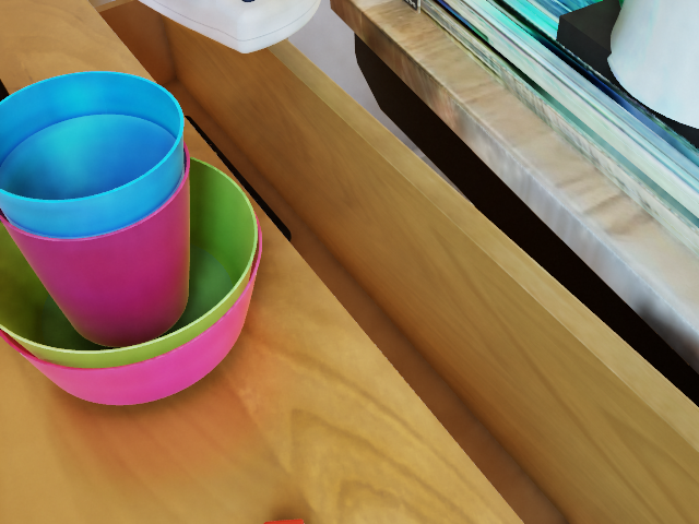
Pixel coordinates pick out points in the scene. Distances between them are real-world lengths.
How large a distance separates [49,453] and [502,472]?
0.33m

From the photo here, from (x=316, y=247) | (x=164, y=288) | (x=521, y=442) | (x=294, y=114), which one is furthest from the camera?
(x=316, y=247)

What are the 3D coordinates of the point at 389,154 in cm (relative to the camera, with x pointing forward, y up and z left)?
(53.0, 7.1, -2.6)

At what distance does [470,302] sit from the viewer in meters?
0.51

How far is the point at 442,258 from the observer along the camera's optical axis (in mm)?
519

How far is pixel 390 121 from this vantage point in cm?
129.0

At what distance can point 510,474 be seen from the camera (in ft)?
1.83

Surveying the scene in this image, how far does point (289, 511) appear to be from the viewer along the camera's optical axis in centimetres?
31.8

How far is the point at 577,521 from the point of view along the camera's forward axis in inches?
20.52

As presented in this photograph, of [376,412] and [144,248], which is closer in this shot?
[144,248]

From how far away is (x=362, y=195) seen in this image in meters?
0.59

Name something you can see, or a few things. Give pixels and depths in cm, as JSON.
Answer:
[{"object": "pinkish red bowl", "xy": [193, 367], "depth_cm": 33.7}, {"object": "blue cup", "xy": [102, 166], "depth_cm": 35.0}]

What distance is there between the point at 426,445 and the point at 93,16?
16.28 inches

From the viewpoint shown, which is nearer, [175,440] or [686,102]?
[175,440]

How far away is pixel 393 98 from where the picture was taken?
660 mm

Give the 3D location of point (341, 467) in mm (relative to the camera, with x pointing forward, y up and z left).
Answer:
(329, -85, 3)

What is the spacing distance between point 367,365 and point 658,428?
0.15 m

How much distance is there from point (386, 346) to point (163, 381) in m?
0.32
